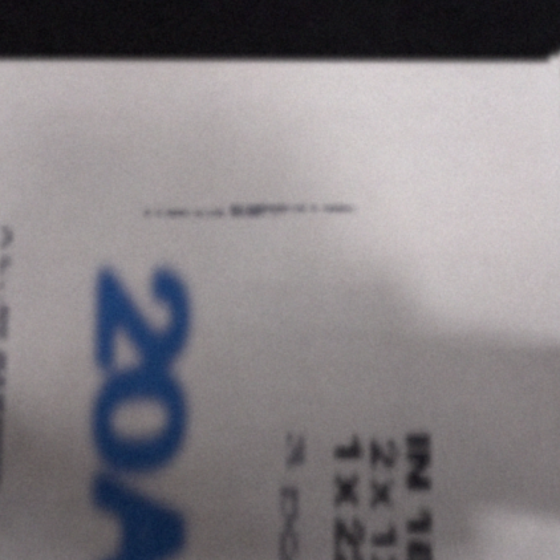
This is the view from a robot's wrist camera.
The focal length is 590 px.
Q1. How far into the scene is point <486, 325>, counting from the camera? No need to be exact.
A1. 6 cm

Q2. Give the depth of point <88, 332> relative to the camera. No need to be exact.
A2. 6 cm

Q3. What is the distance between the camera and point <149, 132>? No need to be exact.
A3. 6 cm

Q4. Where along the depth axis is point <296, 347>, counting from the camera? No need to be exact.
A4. 6 cm

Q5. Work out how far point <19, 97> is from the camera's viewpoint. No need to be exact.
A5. 6 cm

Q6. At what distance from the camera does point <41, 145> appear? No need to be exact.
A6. 6 cm

